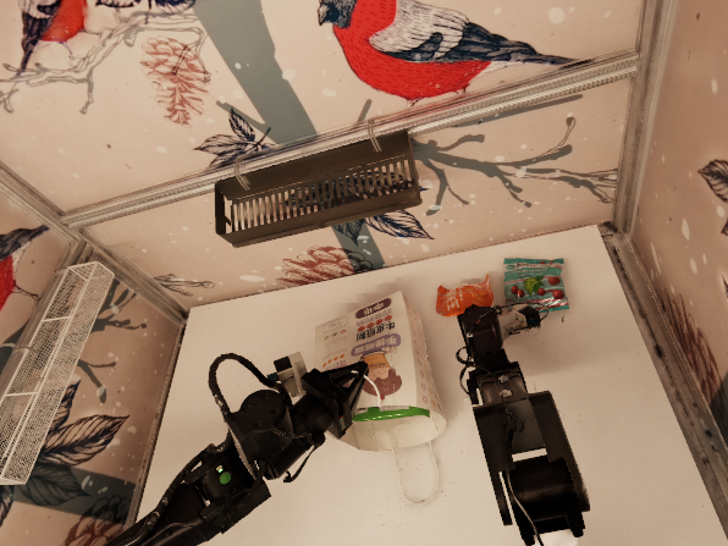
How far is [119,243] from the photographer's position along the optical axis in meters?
1.14

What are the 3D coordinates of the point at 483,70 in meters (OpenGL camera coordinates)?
(0.206, 0.350, -0.789)

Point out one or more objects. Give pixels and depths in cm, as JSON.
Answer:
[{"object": "white wire mesh basket", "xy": [21, 480], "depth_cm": 78.2}, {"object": "orange snack bag", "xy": [469, 297], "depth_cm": 98.7}, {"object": "white paper bag", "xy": [402, 319], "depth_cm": 90.8}, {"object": "dark hanging basket", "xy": [385, 204], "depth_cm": 82.0}]

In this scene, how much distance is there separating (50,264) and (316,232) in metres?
0.59

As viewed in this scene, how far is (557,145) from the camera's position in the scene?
0.91 metres

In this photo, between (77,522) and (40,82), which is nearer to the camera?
(40,82)

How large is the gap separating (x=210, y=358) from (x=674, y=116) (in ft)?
3.67

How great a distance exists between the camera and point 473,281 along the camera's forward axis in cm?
108.0

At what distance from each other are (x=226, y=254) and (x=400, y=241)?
1.463ft

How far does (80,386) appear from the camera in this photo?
1040mm

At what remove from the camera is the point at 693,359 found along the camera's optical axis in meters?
0.85

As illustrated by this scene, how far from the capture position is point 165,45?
2.502 ft

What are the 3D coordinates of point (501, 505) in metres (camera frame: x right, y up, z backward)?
(0.145, -0.244, -0.485)

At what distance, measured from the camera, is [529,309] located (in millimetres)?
881

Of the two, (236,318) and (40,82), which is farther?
(236,318)

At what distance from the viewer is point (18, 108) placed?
838mm

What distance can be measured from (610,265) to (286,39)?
790 mm

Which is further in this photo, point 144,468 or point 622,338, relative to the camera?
point 144,468
